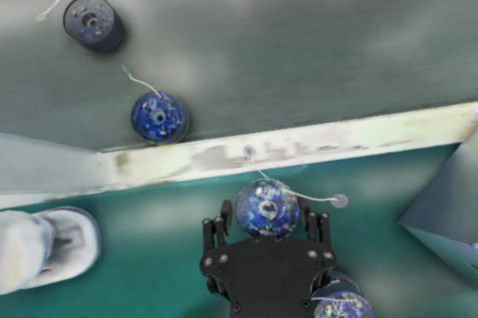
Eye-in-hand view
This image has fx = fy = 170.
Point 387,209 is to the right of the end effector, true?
Yes

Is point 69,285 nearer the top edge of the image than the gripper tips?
No

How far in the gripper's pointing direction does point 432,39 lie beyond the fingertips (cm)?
Roughly 15.4 cm

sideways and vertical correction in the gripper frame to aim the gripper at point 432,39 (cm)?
23.7 cm to the right and 15.9 cm up

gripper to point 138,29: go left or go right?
Left

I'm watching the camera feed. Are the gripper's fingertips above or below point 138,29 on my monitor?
Below

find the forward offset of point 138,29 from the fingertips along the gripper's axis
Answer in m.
Roughly 0.176 m

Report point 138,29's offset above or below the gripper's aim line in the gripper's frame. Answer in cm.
17.1 cm up

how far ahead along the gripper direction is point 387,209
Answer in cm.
Roughly 1.9 cm

